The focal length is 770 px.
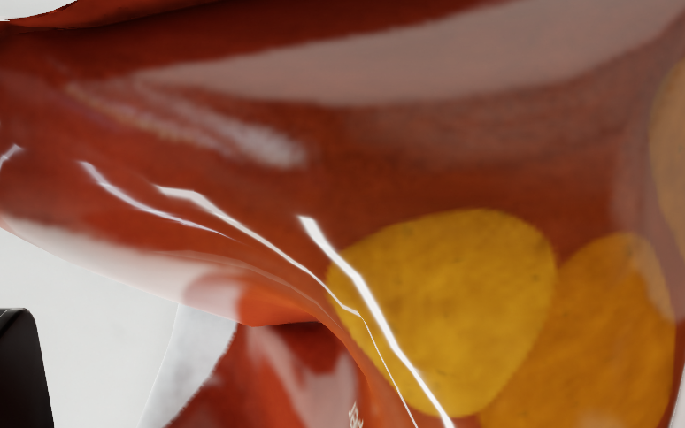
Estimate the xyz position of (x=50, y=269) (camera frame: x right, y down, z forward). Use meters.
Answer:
(-0.057, 0.011, 0.154)

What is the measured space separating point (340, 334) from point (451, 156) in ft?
0.074

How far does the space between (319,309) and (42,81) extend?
4.0 cm

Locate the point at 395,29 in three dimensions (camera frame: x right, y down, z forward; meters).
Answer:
(0.006, -0.020, 0.083)

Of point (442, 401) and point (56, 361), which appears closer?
point (442, 401)

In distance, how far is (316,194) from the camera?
75mm

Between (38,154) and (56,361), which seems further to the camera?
(56,361)

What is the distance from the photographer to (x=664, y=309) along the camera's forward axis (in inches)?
2.93

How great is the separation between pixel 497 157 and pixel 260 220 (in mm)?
24

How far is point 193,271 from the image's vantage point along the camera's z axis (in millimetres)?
89

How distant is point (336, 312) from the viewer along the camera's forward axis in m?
0.079

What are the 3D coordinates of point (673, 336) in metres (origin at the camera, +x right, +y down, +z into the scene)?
(0.033, 0.012, 0.076)

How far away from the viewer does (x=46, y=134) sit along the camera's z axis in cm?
8.6

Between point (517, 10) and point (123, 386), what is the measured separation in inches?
4.89

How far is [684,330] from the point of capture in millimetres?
77

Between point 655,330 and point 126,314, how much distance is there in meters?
0.113

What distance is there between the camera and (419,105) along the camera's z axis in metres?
0.076

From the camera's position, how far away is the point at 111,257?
0.095 meters

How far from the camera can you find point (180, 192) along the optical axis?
8.0cm
